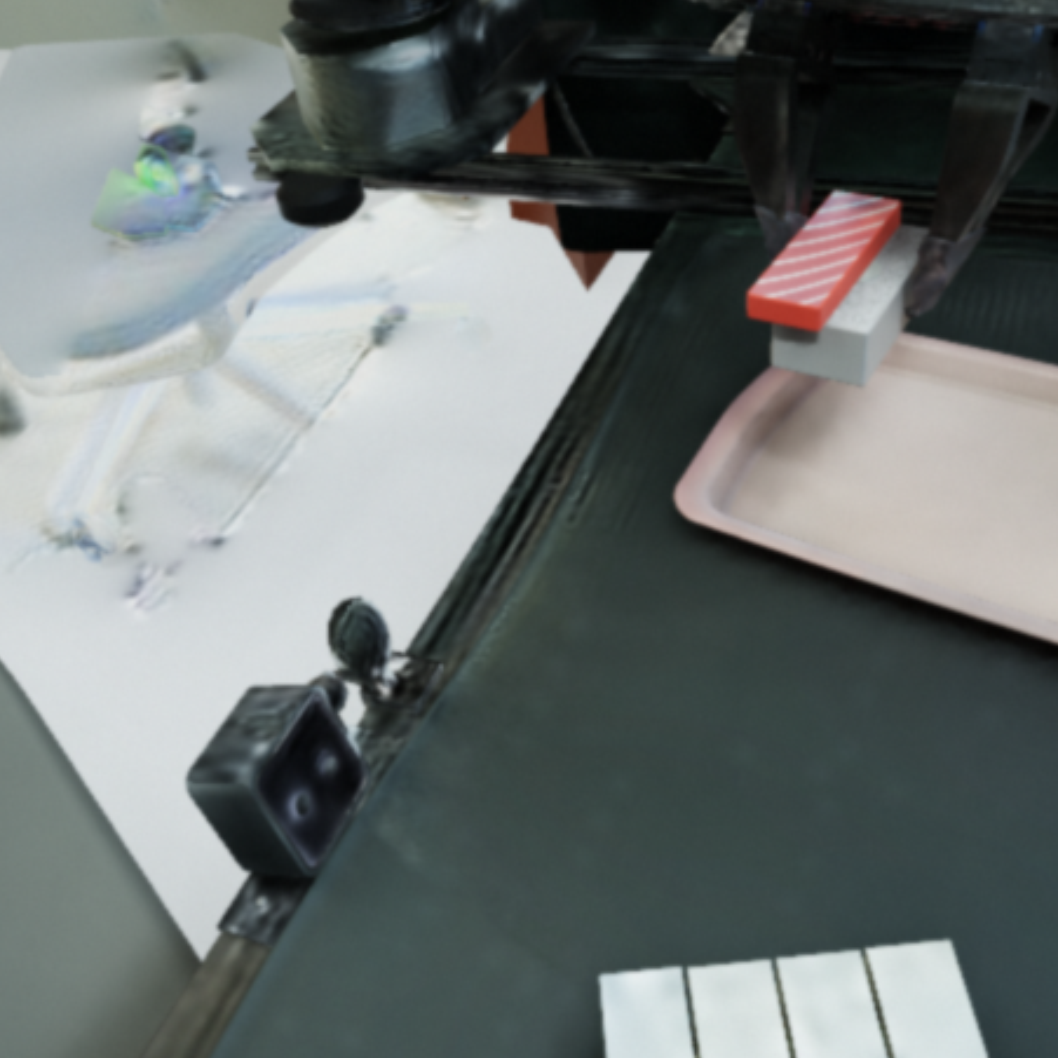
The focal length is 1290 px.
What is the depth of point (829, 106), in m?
0.456
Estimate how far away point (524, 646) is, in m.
0.480
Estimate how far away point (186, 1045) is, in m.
0.381
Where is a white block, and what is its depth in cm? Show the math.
Position in the image: (742, 1049)
Endpoints: (694, 1037), (783, 1026)
Size in pixels = √((783 − 694)² + (1037 − 1026)²) = 90 px
Real size ≈ 2.2 cm
Distance from the camera = focal length × real size ÷ size in pixels = 1290 × 2.2 ÷ 90 = 31.5 cm
